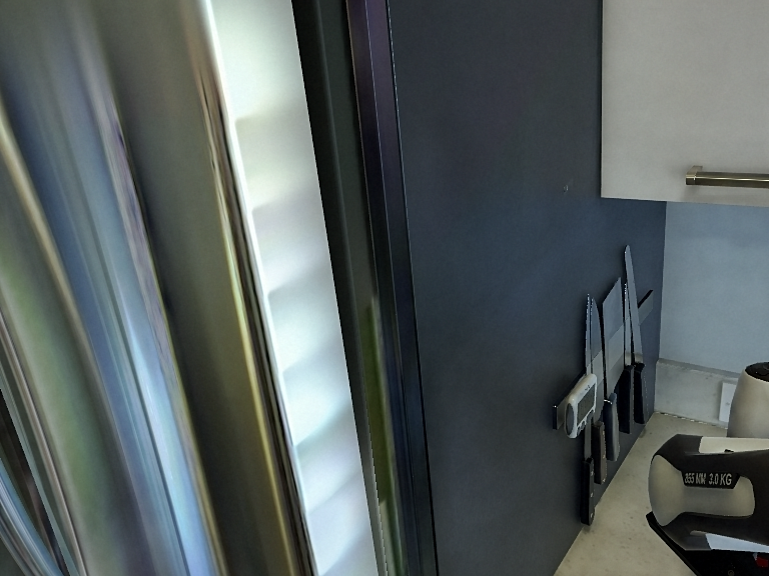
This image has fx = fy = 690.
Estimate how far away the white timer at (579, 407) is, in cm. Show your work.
True span ≈ 7.1 cm
Edges: (578, 434), (582, 379)
Span in pixels = sqrt((582 - 578)^2 + (434 - 379)^2) = 55 px
Distance = focal length * true span / span in pixels = 690 * 7.1 / 55 = 89.1 cm
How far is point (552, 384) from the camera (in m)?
0.86
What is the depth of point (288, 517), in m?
0.55
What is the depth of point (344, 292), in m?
0.56
